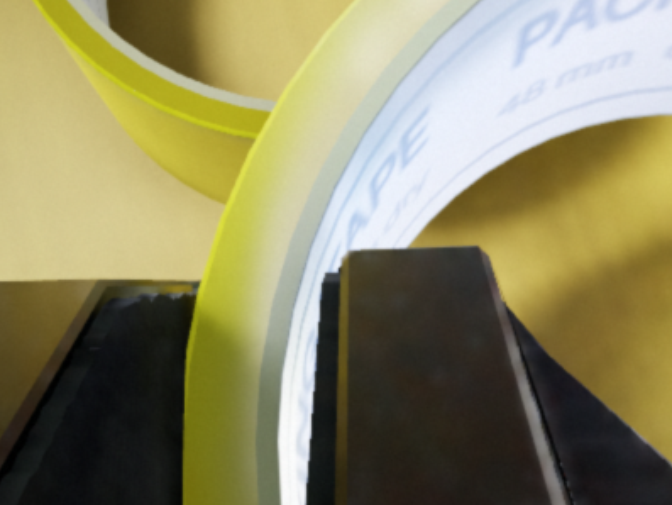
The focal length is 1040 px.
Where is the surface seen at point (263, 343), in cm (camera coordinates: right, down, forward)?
(-0.5, 0.6, 7.0)

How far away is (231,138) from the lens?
12.8cm

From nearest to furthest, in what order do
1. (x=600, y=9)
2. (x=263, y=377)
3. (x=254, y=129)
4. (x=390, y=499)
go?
(x=390, y=499) → (x=263, y=377) → (x=600, y=9) → (x=254, y=129)

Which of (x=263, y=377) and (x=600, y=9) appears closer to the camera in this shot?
(x=263, y=377)

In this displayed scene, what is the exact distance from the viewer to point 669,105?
118 mm

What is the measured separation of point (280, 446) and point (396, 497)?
3.9 centimetres

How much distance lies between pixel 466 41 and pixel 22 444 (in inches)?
2.00

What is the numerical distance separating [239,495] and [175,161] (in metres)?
0.094

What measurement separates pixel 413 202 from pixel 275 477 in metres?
0.043

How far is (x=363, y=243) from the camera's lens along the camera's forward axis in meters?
0.093

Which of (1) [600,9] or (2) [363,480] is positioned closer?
(2) [363,480]

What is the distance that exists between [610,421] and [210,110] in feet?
0.283

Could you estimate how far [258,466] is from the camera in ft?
0.225

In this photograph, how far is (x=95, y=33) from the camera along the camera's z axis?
0.128m

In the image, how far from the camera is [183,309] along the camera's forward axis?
70 mm

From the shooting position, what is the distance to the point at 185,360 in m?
0.070

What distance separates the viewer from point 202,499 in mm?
68

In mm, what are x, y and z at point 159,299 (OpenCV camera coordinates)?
(-10, 3, 62)

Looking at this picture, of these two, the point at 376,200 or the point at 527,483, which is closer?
the point at 527,483

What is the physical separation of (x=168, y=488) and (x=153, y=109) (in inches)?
2.91

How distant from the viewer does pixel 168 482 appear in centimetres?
6.4

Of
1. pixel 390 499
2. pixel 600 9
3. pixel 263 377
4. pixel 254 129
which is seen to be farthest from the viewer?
pixel 254 129

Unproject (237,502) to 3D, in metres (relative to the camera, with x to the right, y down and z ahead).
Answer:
(-0.006, 0.016, 0.068)
